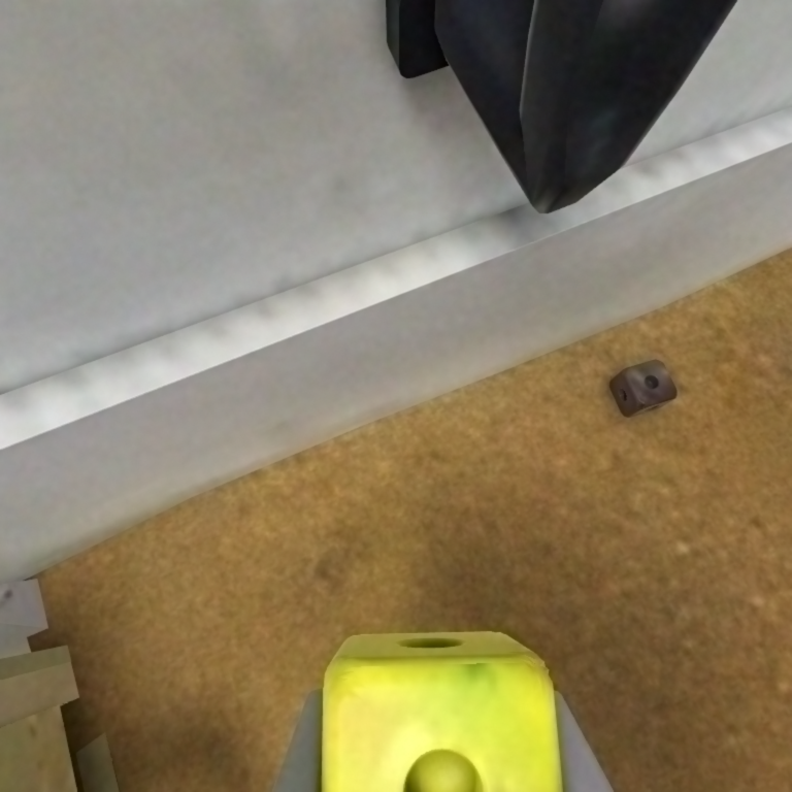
Right now, the dark block at (645, 389) is 0.385 meters from the gripper tips.
